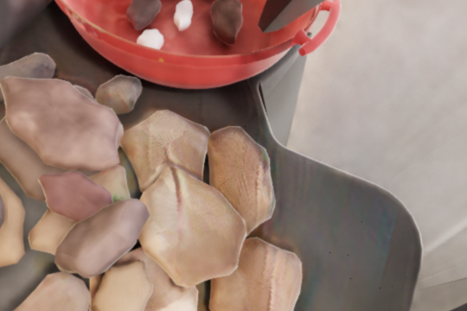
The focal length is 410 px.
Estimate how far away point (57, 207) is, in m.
0.142
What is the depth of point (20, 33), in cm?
21.6
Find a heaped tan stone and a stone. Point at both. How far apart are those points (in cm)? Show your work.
Heaped tan stone: at (207, 233), depth ≈ 14.4 cm
Stone: at (92, 242), depth ≈ 12.8 cm
Offset across the image ≈ 3.4 cm
Depth offset = 14.4 - 12.8 = 1.6 cm
Straight-line distance = √(offset across the image² + depth offset²) = √(3.4² + 1.6²) = 3.8 cm
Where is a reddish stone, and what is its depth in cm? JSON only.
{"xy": [85, 198], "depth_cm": 14.5}
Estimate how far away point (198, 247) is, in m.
0.138
